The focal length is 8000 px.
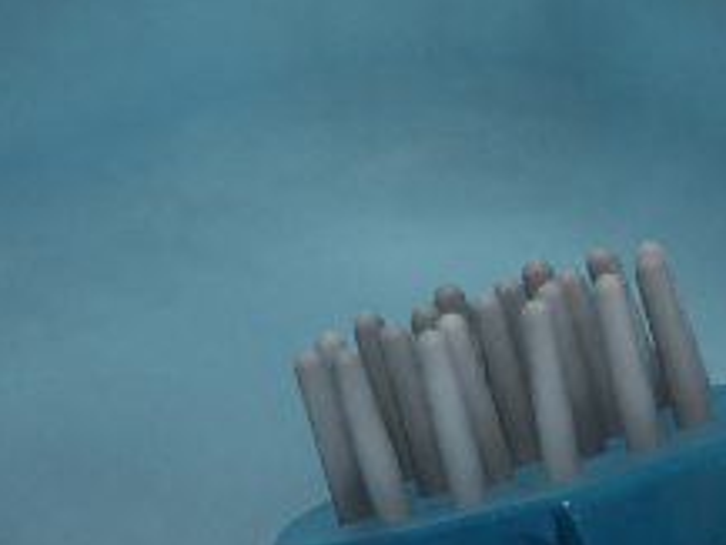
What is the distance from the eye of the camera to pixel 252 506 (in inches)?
24.92

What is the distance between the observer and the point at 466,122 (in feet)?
2.252

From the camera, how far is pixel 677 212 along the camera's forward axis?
66.8 cm

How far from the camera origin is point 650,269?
23.28 inches

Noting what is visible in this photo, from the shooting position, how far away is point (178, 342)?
662 mm

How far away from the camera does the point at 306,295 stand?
2.195 ft

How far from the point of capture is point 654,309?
23.29 inches

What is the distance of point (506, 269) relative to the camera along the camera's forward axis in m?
0.670

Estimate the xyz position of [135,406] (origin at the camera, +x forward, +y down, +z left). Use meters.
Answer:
(0.652, 0.011, 0.019)

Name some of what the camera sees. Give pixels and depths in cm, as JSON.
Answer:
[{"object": "blue brush", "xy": [493, 533], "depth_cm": 57.9}]
